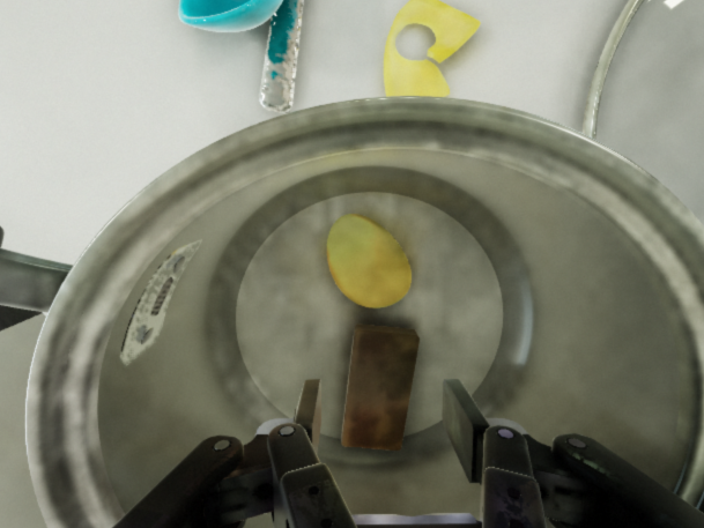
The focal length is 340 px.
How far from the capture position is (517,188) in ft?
0.321

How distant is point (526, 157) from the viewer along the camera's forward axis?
0.072 meters

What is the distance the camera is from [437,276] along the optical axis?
6.70 inches

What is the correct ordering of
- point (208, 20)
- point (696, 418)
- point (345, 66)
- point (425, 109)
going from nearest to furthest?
point (425, 109)
point (696, 418)
point (208, 20)
point (345, 66)

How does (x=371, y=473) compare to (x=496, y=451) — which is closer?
(x=496, y=451)

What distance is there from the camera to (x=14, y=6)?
0.145m

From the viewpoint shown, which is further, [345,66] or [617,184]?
[345,66]

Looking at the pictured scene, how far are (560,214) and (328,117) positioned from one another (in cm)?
7.2

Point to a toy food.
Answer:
(357, 247)

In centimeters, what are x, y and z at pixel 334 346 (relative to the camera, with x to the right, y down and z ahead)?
(-0.9, 4.3, 17.8)

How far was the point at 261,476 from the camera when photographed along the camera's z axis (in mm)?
97

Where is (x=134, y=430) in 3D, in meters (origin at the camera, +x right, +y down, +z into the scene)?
(-0.070, 0.053, 0.108)

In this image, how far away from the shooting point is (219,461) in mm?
91

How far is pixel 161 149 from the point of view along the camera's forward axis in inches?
6.24

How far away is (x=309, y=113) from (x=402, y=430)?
16.7 cm

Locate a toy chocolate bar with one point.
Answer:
(379,374)

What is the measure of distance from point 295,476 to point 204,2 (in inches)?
6.70

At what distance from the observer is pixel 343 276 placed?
158 mm

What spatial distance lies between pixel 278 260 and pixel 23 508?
0.834ft
